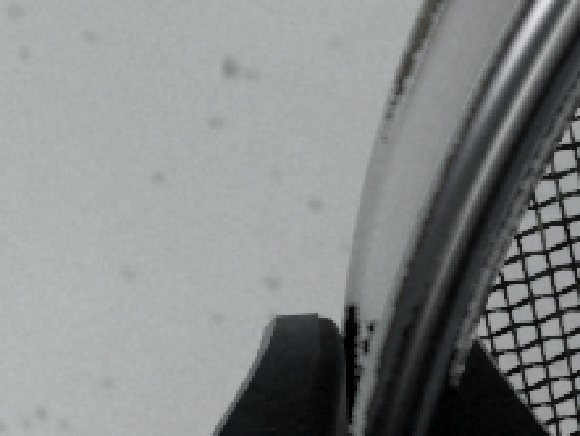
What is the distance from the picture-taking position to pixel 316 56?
28.2cm

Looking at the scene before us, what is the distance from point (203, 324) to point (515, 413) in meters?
0.176

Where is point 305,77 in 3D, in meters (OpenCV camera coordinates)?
(0.003, -0.030, 0.281)

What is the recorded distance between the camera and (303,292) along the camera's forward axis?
270 millimetres

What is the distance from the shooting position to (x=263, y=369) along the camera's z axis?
109 mm

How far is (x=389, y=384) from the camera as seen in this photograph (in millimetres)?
82

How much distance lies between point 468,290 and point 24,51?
22.3 cm

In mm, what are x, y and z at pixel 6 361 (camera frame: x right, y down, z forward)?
(-56, 28, 271)

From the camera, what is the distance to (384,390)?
8.2cm

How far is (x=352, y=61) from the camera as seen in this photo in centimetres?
28.1

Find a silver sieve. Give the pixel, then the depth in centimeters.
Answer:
[499, 22], 9.1 centimeters

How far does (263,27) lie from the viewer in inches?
11.19

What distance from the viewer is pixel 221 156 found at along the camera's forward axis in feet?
0.912
